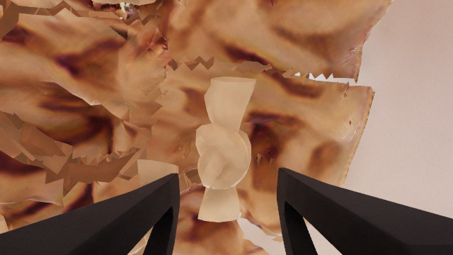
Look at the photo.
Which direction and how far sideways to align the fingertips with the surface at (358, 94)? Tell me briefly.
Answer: Just about 60 mm to the right.
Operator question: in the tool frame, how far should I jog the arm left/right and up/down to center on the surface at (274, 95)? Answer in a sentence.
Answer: Shift 20 mm to the right and 33 mm up.
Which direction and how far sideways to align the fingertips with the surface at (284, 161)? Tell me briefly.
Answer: Just about 29 mm to the right.
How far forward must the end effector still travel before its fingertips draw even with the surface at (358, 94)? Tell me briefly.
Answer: About 27 mm along the axis.
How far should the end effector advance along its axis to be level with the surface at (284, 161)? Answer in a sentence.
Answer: It's 28 mm.
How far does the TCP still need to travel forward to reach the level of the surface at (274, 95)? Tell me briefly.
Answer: The surface at (274, 95): 18 mm.
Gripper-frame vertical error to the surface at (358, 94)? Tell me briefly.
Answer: 31 mm up relative to the gripper axis.
